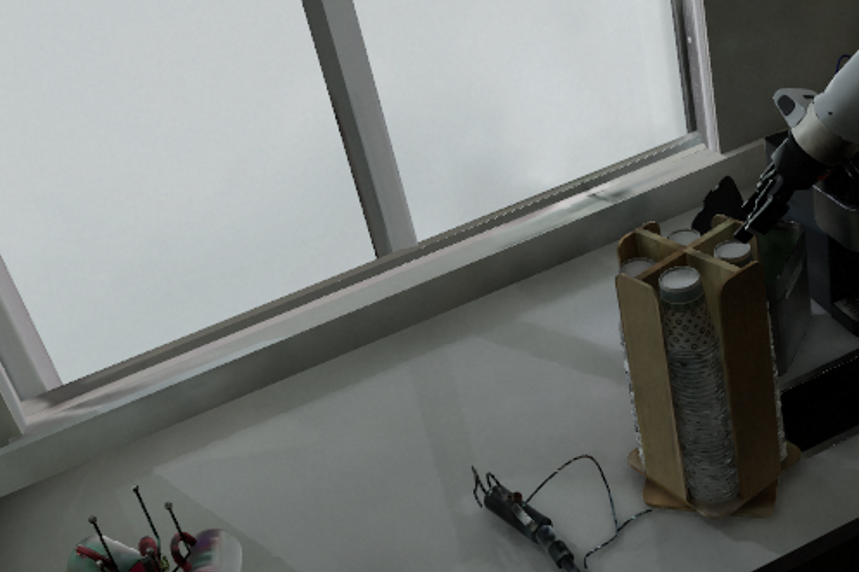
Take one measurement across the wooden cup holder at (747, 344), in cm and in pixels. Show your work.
Actual size ~ 47.8 cm
Opposite edges: (699, 238), (719, 519)
Size in the image = sqrt((719 - 699)**2 + (519 - 238)**2) = 282 px
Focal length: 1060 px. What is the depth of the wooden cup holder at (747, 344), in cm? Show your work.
Depth = focal length * actual size / size in the image = 1060 * 47.8 / 282 = 179.7 cm
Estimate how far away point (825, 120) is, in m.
1.381
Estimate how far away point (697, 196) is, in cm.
267.8
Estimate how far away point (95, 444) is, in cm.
237.7
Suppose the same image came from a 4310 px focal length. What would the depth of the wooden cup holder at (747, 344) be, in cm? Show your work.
Depth = focal length * actual size / size in the image = 4310 * 47.8 / 282 = 730.6 cm
